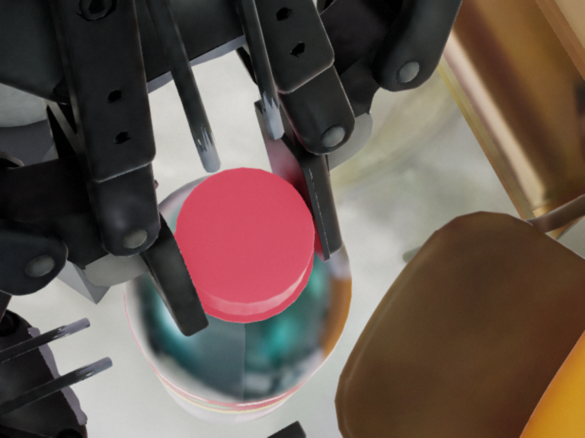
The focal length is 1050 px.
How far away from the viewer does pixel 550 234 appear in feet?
5.162

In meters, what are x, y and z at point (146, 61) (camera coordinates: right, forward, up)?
(-0.024, 0.173, 0.026)

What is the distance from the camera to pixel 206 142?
0.559 feet

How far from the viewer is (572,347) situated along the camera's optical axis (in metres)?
1.167

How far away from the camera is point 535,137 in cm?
147.8

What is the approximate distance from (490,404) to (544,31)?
24.68 inches

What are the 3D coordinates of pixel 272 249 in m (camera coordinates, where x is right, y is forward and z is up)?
(-0.004, 0.222, -0.006)

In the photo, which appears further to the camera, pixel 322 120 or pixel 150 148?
pixel 322 120

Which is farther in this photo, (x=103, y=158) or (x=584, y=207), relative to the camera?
(x=584, y=207)

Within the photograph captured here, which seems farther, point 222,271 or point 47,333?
point 47,333

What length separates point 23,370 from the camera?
0.916 feet

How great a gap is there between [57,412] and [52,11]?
15.1cm

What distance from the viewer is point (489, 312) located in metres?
1.172

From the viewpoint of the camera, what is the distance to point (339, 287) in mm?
264

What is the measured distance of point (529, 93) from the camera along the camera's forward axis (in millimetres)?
1495

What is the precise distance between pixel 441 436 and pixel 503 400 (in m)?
0.080

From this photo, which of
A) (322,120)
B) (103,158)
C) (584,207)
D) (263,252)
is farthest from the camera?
(584,207)

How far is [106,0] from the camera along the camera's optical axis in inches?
6.00

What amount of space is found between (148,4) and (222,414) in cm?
22.1

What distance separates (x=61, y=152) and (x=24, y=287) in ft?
0.096

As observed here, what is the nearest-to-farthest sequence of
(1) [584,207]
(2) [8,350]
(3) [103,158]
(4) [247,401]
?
1. (3) [103,158]
2. (2) [8,350]
3. (4) [247,401]
4. (1) [584,207]

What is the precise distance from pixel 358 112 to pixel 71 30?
76 millimetres

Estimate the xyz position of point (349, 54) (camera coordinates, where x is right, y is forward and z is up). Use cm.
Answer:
(1.1, 20.4, 3.2)
